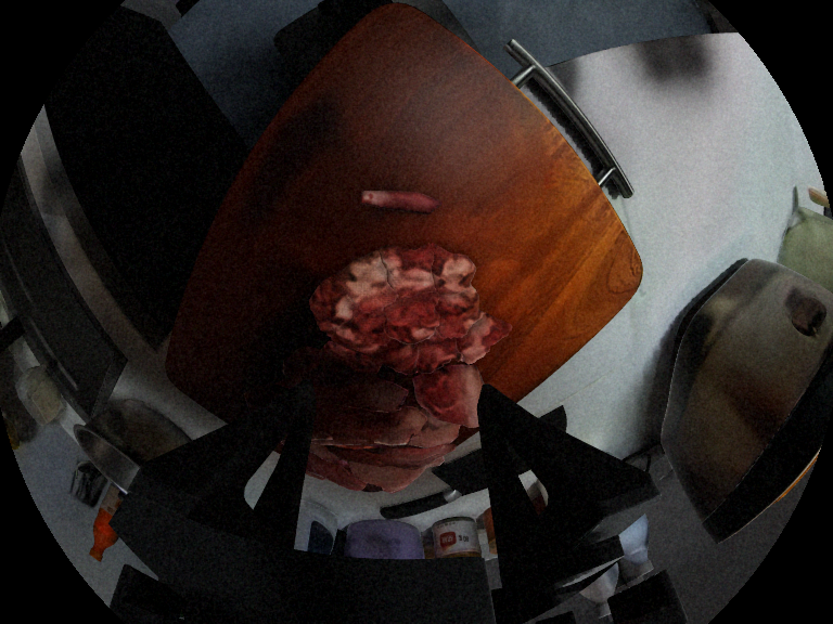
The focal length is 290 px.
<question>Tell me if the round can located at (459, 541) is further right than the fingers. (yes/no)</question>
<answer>yes</answer>
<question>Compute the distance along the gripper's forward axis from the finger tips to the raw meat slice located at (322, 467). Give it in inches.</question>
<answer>2.7 in</answer>
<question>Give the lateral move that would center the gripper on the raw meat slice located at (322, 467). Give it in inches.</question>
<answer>left 3.1 in</answer>
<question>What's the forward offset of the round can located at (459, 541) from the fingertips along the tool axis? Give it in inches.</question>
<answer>3.0 in</answer>
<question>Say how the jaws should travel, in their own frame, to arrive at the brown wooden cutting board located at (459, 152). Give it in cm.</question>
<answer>right 3.8 cm, then up 9.6 cm, then forward 9.9 cm</answer>
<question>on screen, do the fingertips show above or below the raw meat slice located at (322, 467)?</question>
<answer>above</answer>
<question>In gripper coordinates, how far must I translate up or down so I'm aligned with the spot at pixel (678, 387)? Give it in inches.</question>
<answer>down 4.6 in</answer>
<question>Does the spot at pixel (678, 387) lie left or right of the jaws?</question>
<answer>right</answer>
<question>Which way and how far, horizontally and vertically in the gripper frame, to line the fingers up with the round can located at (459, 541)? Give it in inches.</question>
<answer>right 3.2 in, then down 16.7 in</answer>
